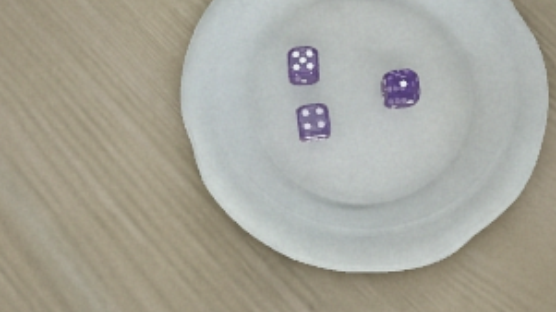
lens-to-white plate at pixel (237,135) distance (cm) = 18.2
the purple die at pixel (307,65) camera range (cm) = 17.7
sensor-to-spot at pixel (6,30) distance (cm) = 21.0
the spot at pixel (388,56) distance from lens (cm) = 19.0
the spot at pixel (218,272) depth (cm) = 17.9
